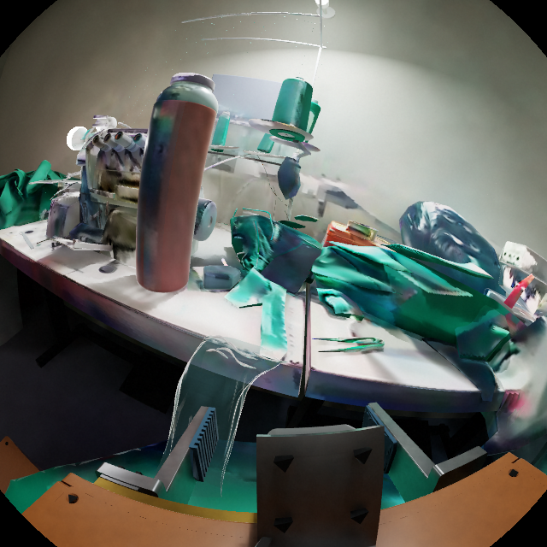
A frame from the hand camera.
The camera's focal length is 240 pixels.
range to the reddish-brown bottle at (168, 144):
9.0 in.
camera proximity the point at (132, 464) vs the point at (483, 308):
The point at (132, 464).
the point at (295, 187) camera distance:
23.9 in.
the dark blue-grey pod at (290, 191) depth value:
24.1 in.
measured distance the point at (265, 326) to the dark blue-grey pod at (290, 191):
17.0 in.
